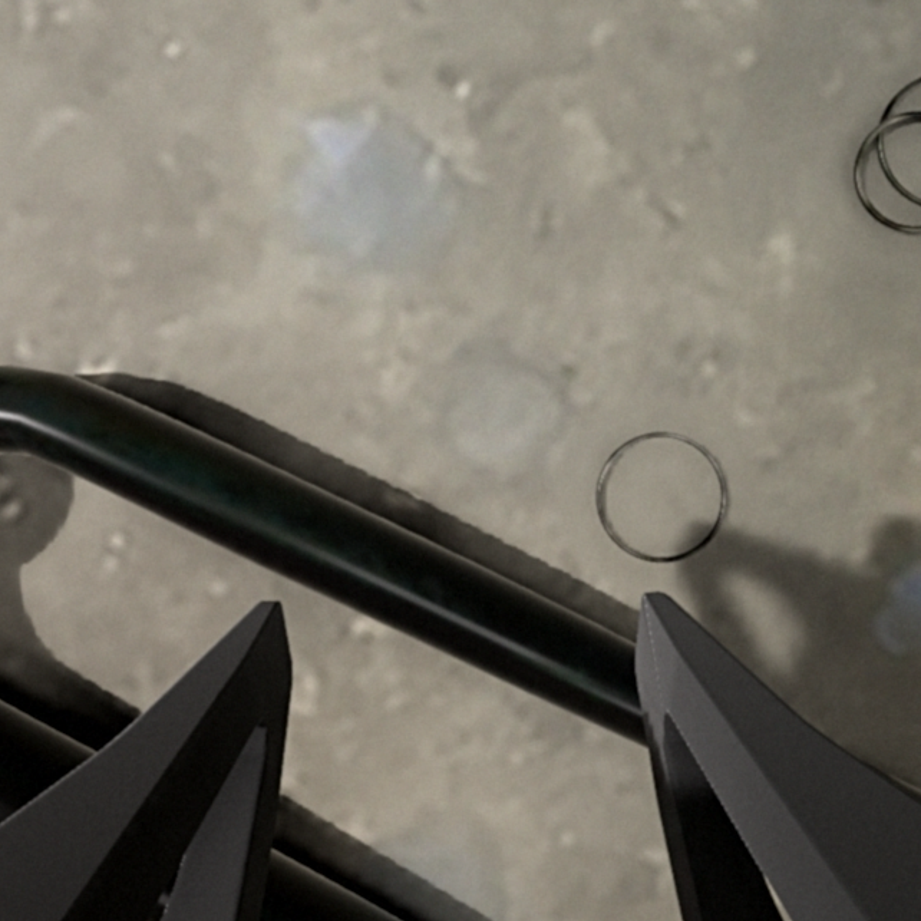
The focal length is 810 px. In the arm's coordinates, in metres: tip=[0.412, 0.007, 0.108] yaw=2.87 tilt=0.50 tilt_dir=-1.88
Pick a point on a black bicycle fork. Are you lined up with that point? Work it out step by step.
Black bicycle fork: at (164, 456)
Going straight down, the gripper lands at: (454, 498)
Error right in the image ≈ -0.069 m
Error up in the image ≈ 0.018 m
Image right, in the arm's axes = (cos(yaw), sin(yaw)) = (cos(2.87), sin(2.87)) = (-0.963, 0.268)
Image up, in the arm's axes = (-sin(yaw), cos(yaw)) = (-0.268, -0.963)
Move = error right · image right + error up · image up = -0.069 · (-0.963, 0.268) + 0.018 · (-0.268, -0.963) = (0.062, -0.036) m
New position = tip + move = (0.412, 0.007) + (0.062, -0.036) = (0.474, -0.029) m
Length of the move = √(0.062² + (-0.036)²) = 0.072 m
Lined up (within 0.02 m)? 0.072 ≥ 0.02, so no
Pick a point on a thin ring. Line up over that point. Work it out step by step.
Thin ring: at (712, 535)
Going straight down, the gripper lands at: (454, 498)
Error right in the image ≈ 0.072 m
Error up in the image ≈ -0.013 m
Image right, in the arm's axes = (cos(yaw), sin(yaw)) = (cos(2.87), sin(2.87)) = (-0.963, 0.268)
Image up, in the arm's axes = (-sin(yaw), cos(yaw)) = (-0.268, -0.963)
Move = error right · image right + error up · image up = 0.072 · (-0.963, 0.268) + (-0.013) · (-0.268, -0.963) = (-0.066, 0.032) m
New position = tip + move = (0.412, 0.007) + (-0.066, 0.032) = (0.346, 0.039) m
Length of the move = √((-0.066)² + 0.032²) = 0.073 m
Lined up already (within 0.02 m)? 0.073 ≥ 0.02, so no
